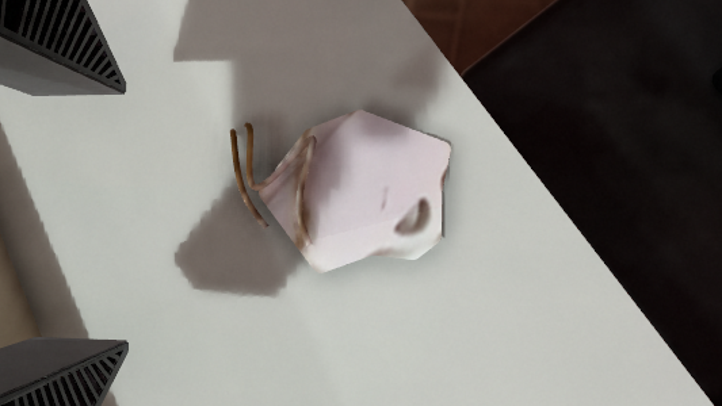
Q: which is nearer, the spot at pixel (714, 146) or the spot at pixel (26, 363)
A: The spot at pixel (26, 363).
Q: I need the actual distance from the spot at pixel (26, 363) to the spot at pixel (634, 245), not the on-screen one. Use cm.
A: 89.7 cm.
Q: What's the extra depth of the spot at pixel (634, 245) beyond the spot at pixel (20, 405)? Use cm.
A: 79.9 cm.
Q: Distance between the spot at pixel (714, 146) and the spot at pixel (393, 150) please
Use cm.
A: 83.2 cm.
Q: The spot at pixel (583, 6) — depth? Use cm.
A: 95.6 cm.
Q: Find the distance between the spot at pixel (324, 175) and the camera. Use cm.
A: 22.9 cm.
